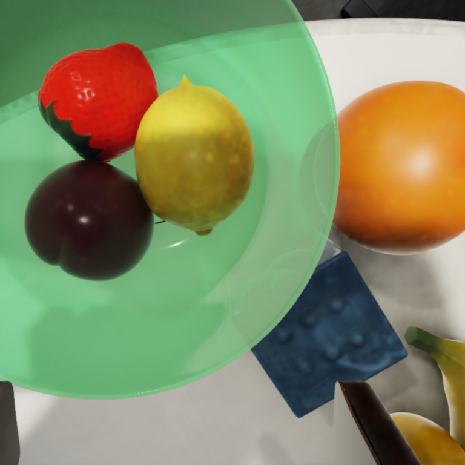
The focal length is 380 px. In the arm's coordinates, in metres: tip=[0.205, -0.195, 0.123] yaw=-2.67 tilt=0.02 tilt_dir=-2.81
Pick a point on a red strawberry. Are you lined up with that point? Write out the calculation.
Red strawberry: at (100, 106)
Going straight down, the gripper lands at: (199, 292)
Offset right in the picture ≈ -0.037 m
Offset up in the picture ≈ 0.079 m
Picture right, in the arm's axes = (cos(yaw), sin(yaw)) = (cos(-2.67), sin(-2.67)) = (-0.891, -0.454)
Picture up, in the arm's axes = (-sin(yaw), cos(yaw)) = (0.454, -0.891)
Move = offset right * picture right + offset up * picture up = -0.037 * (-0.891, -0.454) + 0.079 * (0.454, -0.891) = (0.069, -0.054) m
Goal = tip + move = (0.205, -0.195) + (0.069, -0.054) = (0.274, -0.249) m
Length of the move = sqrt(0.069^2 + (-0.054)^2) = 0.088 m
Lined up (within 0.02 m)? 0.088 >= 0.02, so no
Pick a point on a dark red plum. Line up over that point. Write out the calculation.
Dark red plum: at (109, 231)
Going straight down, the gripper lands at: (199, 292)
Offset right in the picture ≈ -0.034 m
Offset up in the picture ≈ 0.031 m
Picture right, in the arm's axes = (cos(yaw), sin(yaw)) = (cos(-2.67), sin(-2.67)) = (-0.891, -0.454)
Picture up, in the arm's axes = (-sin(yaw), cos(yaw)) = (0.454, -0.891)
Move = offset right * picture right + offset up * picture up = -0.034 * (-0.891, -0.454) + 0.031 * (0.454, -0.891) = (0.044, -0.012) m
Goal = tip + move = (0.205, -0.195) + (0.044, -0.012) = (0.249, -0.207) m
Length of the move = sqrt(0.044^2 + (-0.012)^2) = 0.046 m
Lined up before the move (within 0.02 m)? 0.046 >= 0.02, so no
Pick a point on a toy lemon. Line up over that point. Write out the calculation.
Toy lemon: at (191, 173)
Going straight down, the gripper lands at: (199, 292)
Offset right in the picture ≈ -0.002 m
Offset up in the picture ≈ 0.054 m
Picture right, in the arm's axes = (cos(yaw), sin(yaw)) = (cos(-2.67), sin(-2.67)) = (-0.891, -0.454)
Picture up, in the arm's axes = (-sin(yaw), cos(yaw)) = (0.454, -0.891)
Move = offset right * picture right + offset up * picture up = -0.002 * (-0.891, -0.454) + 0.054 * (0.454, -0.891) = (0.026, -0.047) m
Goal = tip + move = (0.205, -0.195) + (0.026, -0.047) = (0.231, -0.242) m
Length of the move = sqrt(0.026^2 + (-0.047)^2) = 0.054 m
Lined up before the move (within 0.02 m)? 0.054 >= 0.02, so no
